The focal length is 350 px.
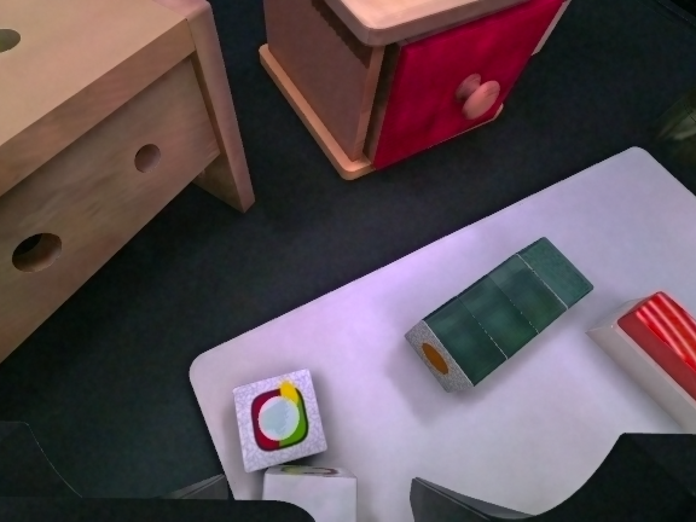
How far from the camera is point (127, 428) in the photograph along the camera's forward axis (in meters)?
0.175

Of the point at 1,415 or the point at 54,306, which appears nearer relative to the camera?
the point at 54,306

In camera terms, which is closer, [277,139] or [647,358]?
[647,358]

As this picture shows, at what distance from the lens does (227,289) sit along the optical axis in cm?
21.2

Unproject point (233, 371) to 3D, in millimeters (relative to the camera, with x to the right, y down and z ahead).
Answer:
(-61, 59, 185)

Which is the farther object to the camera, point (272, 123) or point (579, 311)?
point (272, 123)

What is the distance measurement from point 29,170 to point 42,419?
0.143 m

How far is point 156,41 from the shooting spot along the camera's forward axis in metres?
0.116

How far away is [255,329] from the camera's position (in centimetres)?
19.6

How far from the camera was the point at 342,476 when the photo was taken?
0.458ft

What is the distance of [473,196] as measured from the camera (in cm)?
26.2

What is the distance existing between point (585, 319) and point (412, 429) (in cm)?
12.7

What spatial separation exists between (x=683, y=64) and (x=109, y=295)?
533mm

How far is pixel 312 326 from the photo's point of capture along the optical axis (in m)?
0.200

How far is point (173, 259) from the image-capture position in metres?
0.216

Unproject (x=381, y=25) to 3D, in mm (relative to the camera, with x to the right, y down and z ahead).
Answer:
(14, -103, 155)

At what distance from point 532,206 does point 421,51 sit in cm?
13.8
